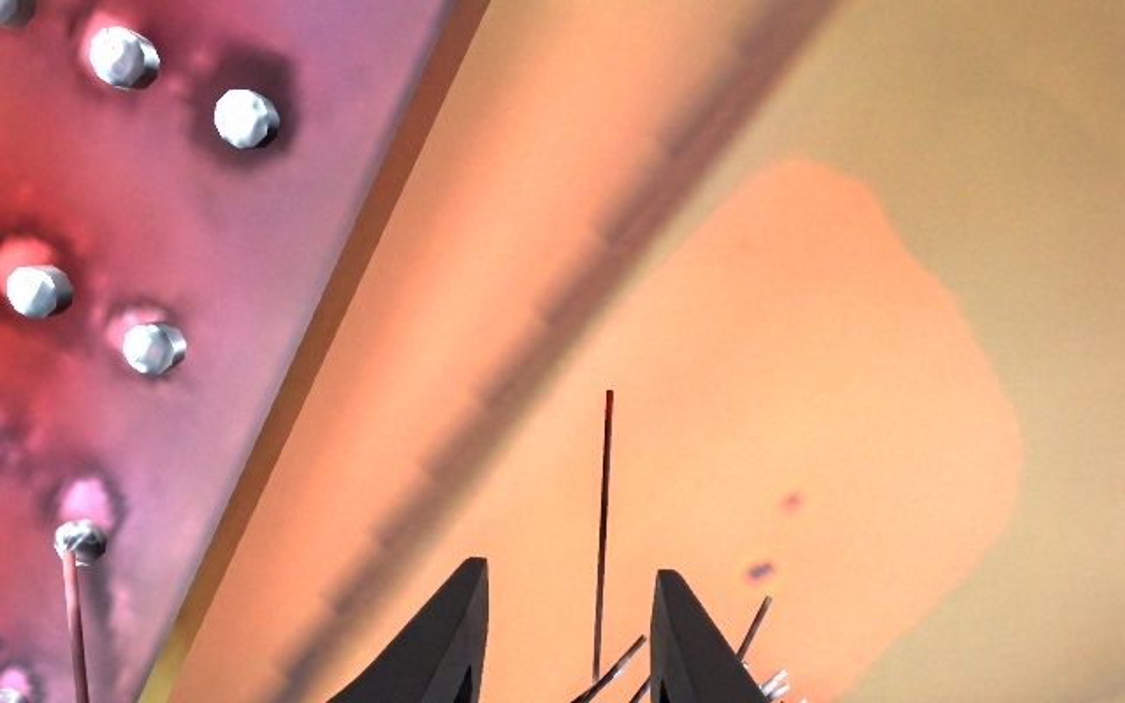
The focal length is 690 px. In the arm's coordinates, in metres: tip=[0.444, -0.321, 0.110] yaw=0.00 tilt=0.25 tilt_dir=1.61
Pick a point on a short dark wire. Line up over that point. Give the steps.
Short dark wire: at (600, 586)
Spot straight below the gripper: (576, 519)
Gap right in the image ≈ 0.005 m
Gap up in the image ≈ -0.012 m
Image right, in the arm's axes = (cos(yaw), sin(yaw)) = (cos(0.00), sin(0.00)) = (1.000, 0.000)
Image up, in the arm's axes = (-sin(yaw), cos(yaw)) = (0.000, 1.000)
Move = gap right · image right + gap up · image up = 0.005 · (1.000, 0.000) + (-0.012) · (0.000, 1.000) = (0.005, -0.012) m
Target = tip + move = (0.444, -0.321) + (0.005, -0.012) = (0.449, -0.333) m
Length of the move = √(0.005² + (-0.012)²) = 0.013 m
Lined up before the move (within 0.02 m)? 0.013 < 0.02, so yes
